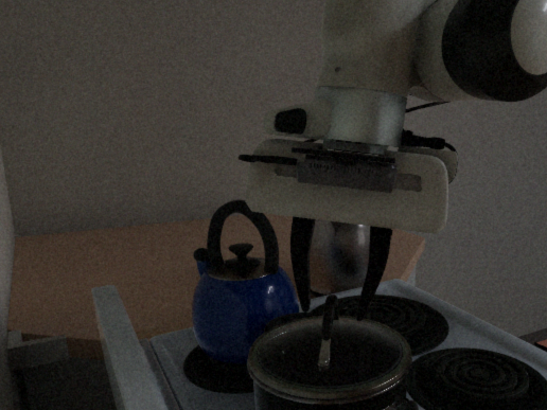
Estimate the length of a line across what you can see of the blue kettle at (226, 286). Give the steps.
Physical size ≈ 13.2 cm
Edges: (192, 298), (281, 267)
Size in pixels = √((281 − 192)² + (298 − 267)²) = 94 px
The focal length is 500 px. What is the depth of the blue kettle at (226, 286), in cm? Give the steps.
Depth = focal length × physical size ÷ size in pixels = 500 × 13.2 ÷ 94 = 70.2 cm
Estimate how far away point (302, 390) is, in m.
0.47
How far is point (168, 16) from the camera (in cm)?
166.5
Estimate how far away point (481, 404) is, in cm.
67.4
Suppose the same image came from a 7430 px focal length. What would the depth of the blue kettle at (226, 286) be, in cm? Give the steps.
Depth = focal length × physical size ÷ size in pixels = 7430 × 13.2 ÷ 94 = 1043.4 cm
